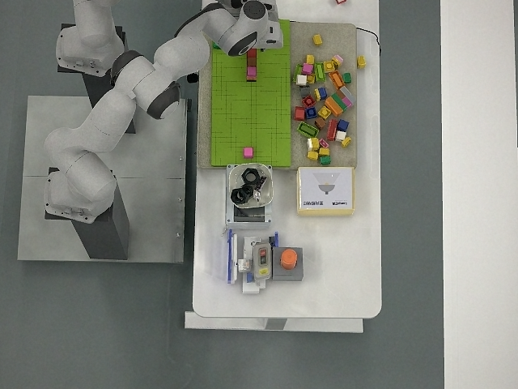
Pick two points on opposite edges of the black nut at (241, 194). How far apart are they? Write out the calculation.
Actual span ~ 6.1 cm
Opposite edges: (230, 197), (250, 193)
Span in the image = sqrt((250 - 230)**2 + (197 - 193)**2) = 20 px
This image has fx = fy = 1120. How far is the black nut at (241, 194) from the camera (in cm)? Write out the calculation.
Distance from the camera = focal length * actual span / span in the image = 1120 * 6.1 / 20 = 341.6 cm
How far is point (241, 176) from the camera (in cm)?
351.8
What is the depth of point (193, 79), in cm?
424.4
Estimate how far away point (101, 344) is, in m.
4.189
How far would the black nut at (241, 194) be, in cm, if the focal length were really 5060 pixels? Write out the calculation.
Distance from the camera = focal length * actual span / span in the image = 5060 * 6.1 / 20 = 1543.3 cm
